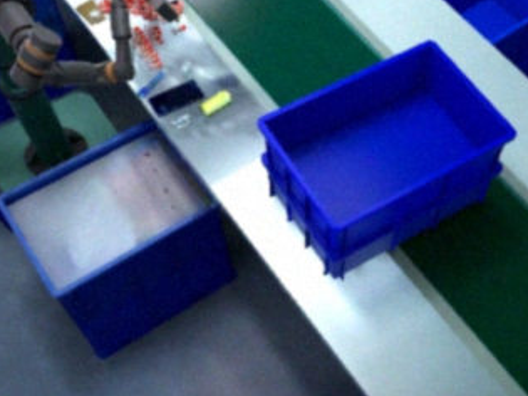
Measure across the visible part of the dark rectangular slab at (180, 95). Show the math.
Physical size ≈ 17.1 cm
Endpoints: (152, 108), (199, 88)
Size in the image = sqrt((199 - 152)^2 + (108 - 88)^2) = 51 px
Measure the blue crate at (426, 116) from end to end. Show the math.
Physical size ≈ 65.9 cm
Endpoints: (284, 207), (485, 97)
Size in the image = sqrt((485 - 284)^2 + (207 - 97)^2) = 229 px
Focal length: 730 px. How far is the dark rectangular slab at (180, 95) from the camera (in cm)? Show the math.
Depth = focal length * physical size / size in the image = 730 * 17.1 / 51 = 244.8 cm
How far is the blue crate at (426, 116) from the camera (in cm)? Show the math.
Depth = focal length * physical size / size in the image = 730 * 65.9 / 229 = 210.1 cm
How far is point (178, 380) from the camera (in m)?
2.788
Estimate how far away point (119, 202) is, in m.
2.540
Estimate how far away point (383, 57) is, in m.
2.625
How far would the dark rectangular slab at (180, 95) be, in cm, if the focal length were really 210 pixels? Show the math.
Depth = focal length * physical size / size in the image = 210 * 17.1 / 51 = 70.4 cm
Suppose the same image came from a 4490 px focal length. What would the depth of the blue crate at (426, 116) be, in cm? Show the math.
Depth = focal length * physical size / size in the image = 4490 * 65.9 / 229 = 1292.1 cm
